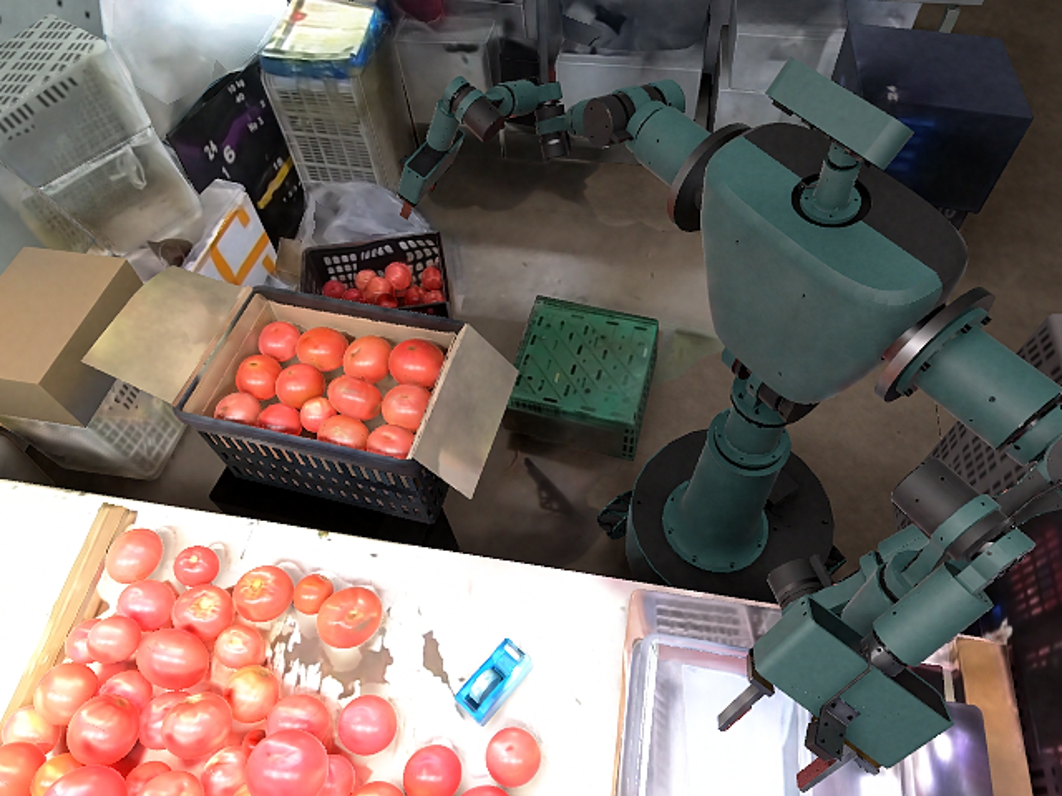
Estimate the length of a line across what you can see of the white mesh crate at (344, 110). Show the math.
Real size ≈ 47.5 cm
Opposite edges: (285, 144), (406, 103)
Apparent size = √((406 − 285)² + (144 − 103)²) = 128 px
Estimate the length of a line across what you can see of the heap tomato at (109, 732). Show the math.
Real size ≈ 8.6 cm
Opposite edges: (73, 714), (134, 745)
Apparent size = √((134 − 73)² + (745 − 714)²) = 68 px
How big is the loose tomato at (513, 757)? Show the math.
Real size ≈ 7.2 cm
Opposite edges: (492, 737), (533, 777)
Apparent size = √((533 − 492)² + (777 − 737)²) = 57 px
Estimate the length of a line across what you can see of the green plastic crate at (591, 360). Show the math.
Real size ≈ 44.3 cm
Opposite edges: (566, 444), (596, 307)
Apparent size = √((596 − 566)² + (444 − 307)²) = 140 px
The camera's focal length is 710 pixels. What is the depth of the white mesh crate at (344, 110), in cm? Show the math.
Depth = focal length × real size ÷ apparent size = 710 × 47.5 ÷ 128 = 263.5 cm
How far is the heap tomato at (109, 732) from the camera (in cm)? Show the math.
Depth = focal length × real size ÷ apparent size = 710 × 8.6 ÷ 68 = 89.8 cm
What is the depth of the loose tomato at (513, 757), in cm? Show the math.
Depth = focal length × real size ÷ apparent size = 710 × 7.2 ÷ 57 = 89.7 cm
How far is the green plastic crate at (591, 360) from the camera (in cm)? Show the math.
Depth = focal length × real size ÷ apparent size = 710 × 44.3 ÷ 140 = 224.7 cm
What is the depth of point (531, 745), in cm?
92.9
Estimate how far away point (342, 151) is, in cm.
254.9
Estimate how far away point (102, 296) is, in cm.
182.5
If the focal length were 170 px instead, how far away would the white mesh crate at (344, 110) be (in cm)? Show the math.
Depth = focal length × real size ÷ apparent size = 170 × 47.5 ÷ 128 = 63.1 cm
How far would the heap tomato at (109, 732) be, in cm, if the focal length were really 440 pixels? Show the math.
Depth = focal length × real size ÷ apparent size = 440 × 8.6 ÷ 68 = 55.6 cm
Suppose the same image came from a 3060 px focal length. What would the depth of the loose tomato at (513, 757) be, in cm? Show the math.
Depth = focal length × real size ÷ apparent size = 3060 × 7.2 ÷ 57 = 386.5 cm
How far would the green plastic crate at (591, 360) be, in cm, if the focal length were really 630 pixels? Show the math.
Depth = focal length × real size ÷ apparent size = 630 × 44.3 ÷ 140 = 199.3 cm
